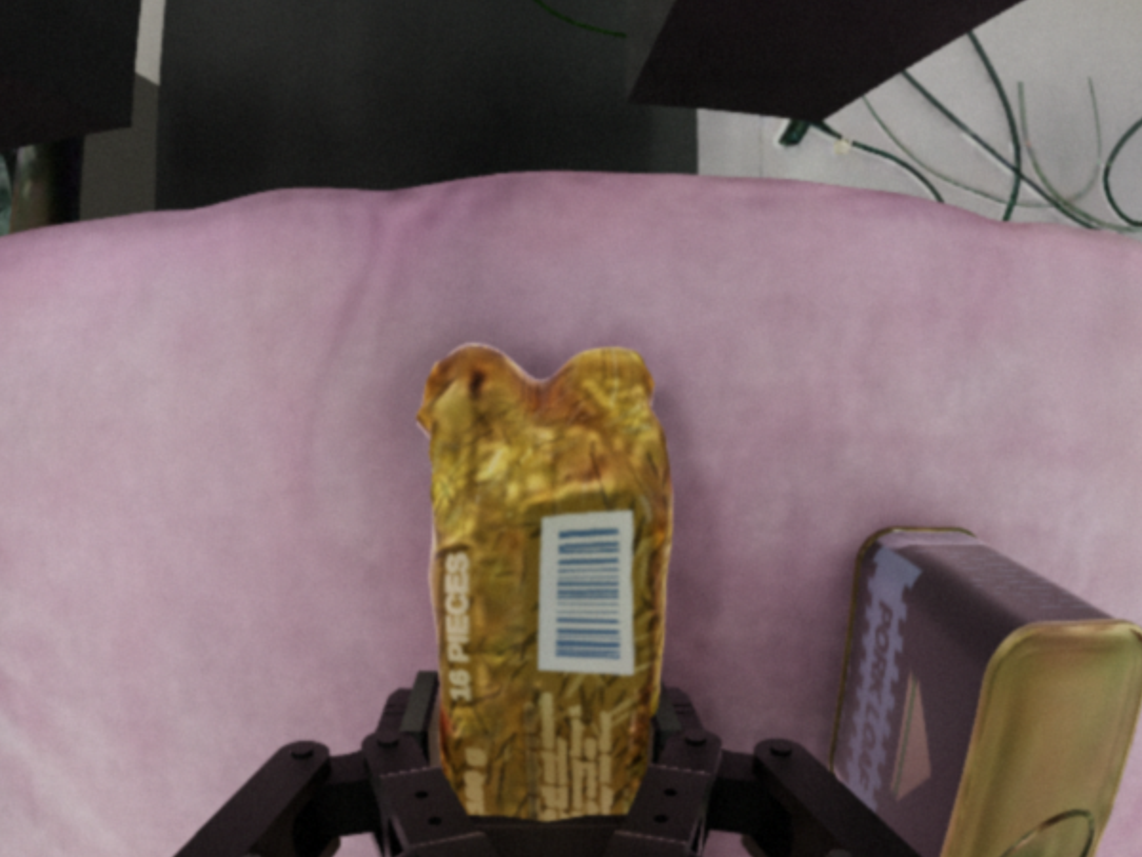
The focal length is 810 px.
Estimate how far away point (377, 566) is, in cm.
23.3
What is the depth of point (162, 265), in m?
0.209
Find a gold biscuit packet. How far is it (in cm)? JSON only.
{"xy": [598, 494], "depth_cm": 16.6}
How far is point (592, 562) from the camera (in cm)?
16.9
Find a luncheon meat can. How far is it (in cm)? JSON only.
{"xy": [948, 736], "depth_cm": 16.5}
